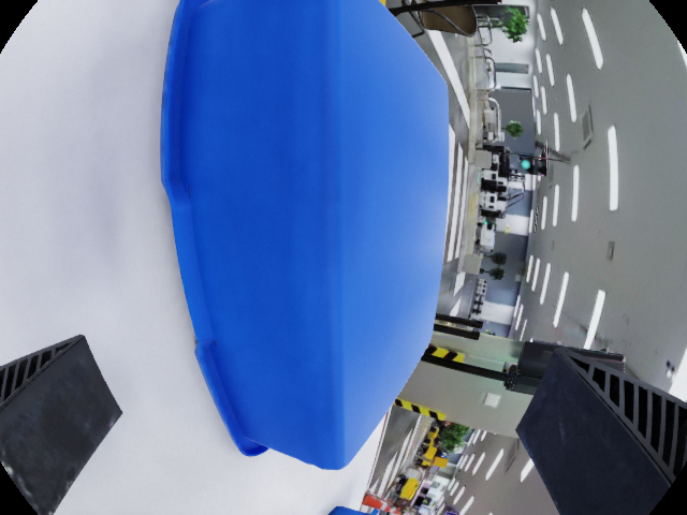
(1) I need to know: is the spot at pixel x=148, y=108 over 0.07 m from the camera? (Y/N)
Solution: Y
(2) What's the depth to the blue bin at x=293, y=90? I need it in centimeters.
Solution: 7.8 cm
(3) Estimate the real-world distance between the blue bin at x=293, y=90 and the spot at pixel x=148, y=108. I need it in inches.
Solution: 2.9 in
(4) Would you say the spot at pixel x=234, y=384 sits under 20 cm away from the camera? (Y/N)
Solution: Y
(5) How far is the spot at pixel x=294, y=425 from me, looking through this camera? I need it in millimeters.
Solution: 131 mm
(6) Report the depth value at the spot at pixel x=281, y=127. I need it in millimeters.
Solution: 84 mm
